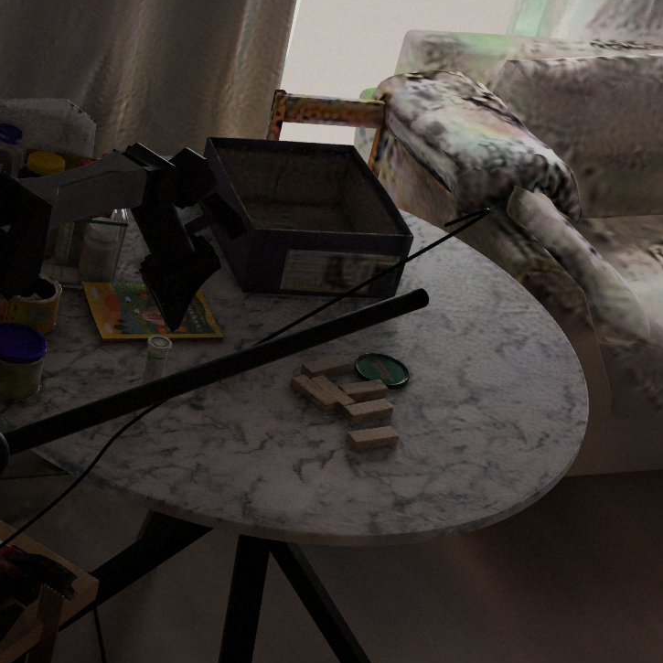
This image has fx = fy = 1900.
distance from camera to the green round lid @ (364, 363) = 2.9 m
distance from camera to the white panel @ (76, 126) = 2.9 m
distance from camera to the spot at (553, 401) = 2.9 m
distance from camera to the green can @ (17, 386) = 2.6 m
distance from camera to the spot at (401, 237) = 3.0 m
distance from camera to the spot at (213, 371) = 1.9 m
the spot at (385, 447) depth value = 2.7 m
